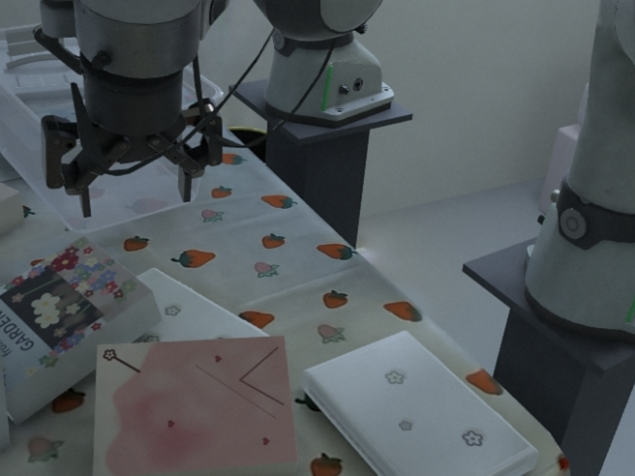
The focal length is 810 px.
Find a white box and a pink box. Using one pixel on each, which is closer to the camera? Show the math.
White box: pixel (380, 381), depth ≈ 79.2 cm
Pink box: pixel (217, 392), depth ≈ 70.1 cm
Comparison: 70.1 < 79.2
Closer to the camera: pink box
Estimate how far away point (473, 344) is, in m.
2.00
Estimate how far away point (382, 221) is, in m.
2.44
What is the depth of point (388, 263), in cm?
226.0
